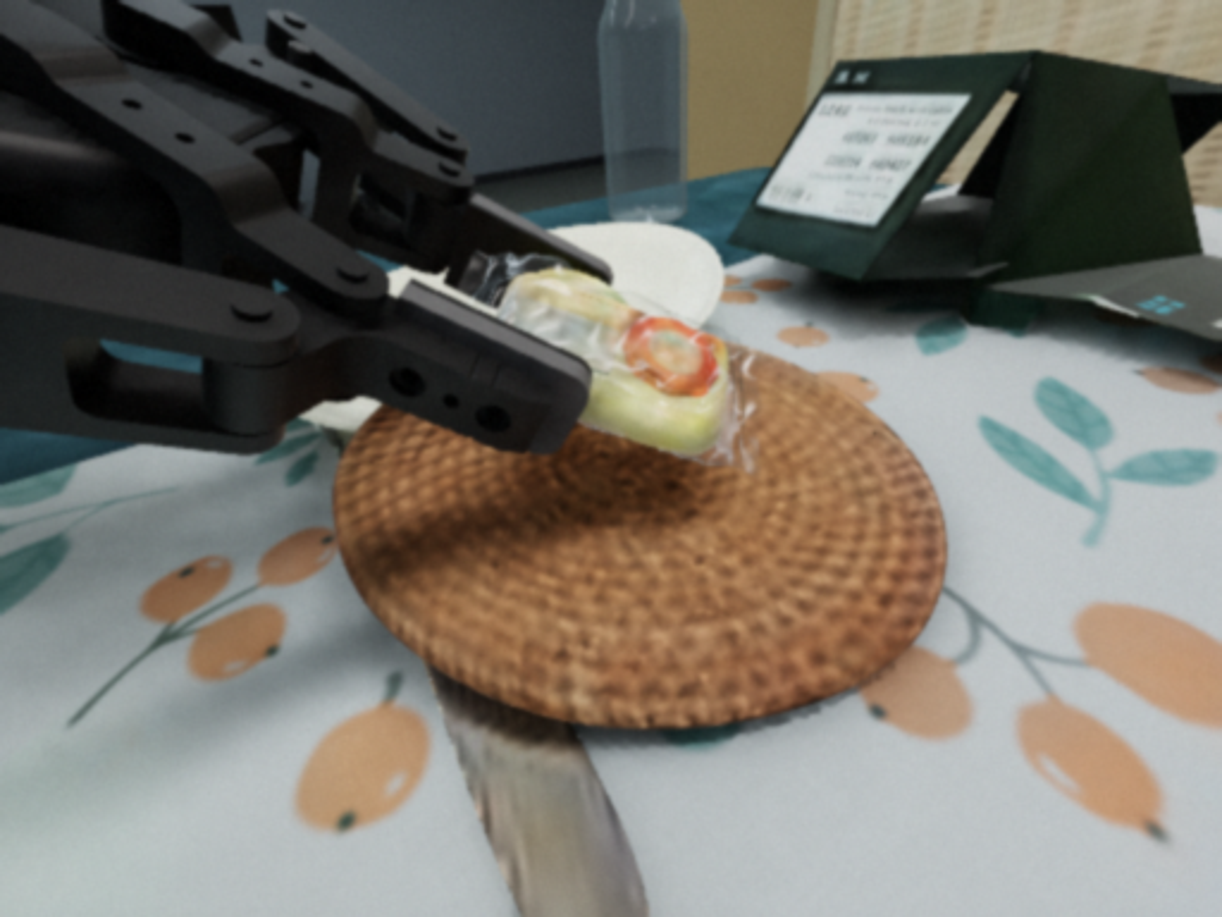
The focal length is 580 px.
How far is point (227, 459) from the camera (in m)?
0.203
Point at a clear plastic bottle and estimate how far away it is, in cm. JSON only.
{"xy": [645, 175], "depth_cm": 43.0}
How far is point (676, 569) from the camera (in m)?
0.127
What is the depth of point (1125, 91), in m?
0.248
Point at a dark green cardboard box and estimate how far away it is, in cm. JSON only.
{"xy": [1063, 204], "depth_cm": 26.0}
